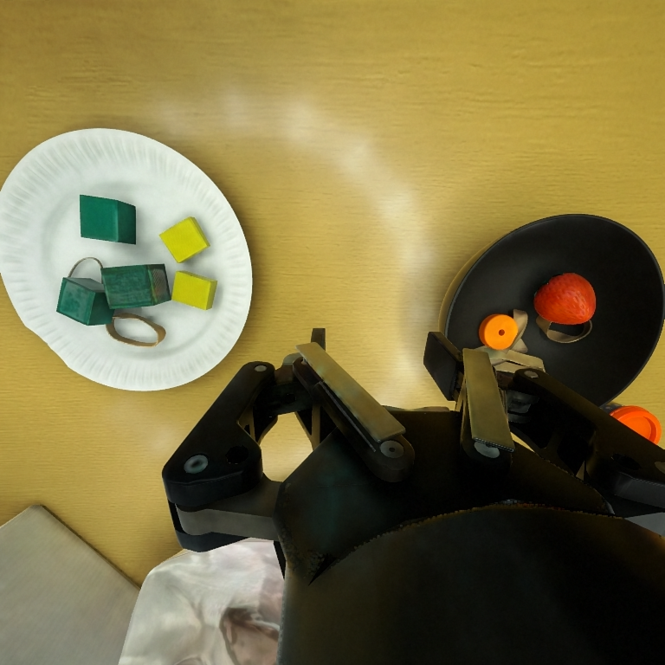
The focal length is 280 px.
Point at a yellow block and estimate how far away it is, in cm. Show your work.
Pixel: (187, 231)
Endpoints: (168, 249), (201, 230)
Size in pixels = sqrt((201 - 168)^2 + (249 - 230)^2) = 38 px
True size ≈ 3.4 cm
Distance from the camera = focal length * true size / size in pixels = 280 * 3.4 / 38 = 25.1 cm
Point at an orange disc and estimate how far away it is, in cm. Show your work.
Pixel: (493, 338)
Endpoints: (481, 323), (514, 339)
Size in pixels = sqrt((514 - 481)^2 + (339 - 323)^2) = 37 px
True size ≈ 3.5 cm
Distance from the camera = focal length * true size / size in pixels = 280 * 3.5 / 37 = 26.5 cm
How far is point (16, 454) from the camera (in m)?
0.313
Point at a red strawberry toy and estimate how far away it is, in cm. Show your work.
Pixel: (577, 298)
Endpoints: (564, 272), (564, 323)
Size in pixels = 323 - 272 = 51 px
True size ≈ 4.4 cm
Distance from the camera = focal length * true size / size in pixels = 280 * 4.4 / 51 = 24.2 cm
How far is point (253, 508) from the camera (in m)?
0.070
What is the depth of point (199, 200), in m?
0.247
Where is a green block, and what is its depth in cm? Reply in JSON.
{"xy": [87, 308], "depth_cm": 24.4}
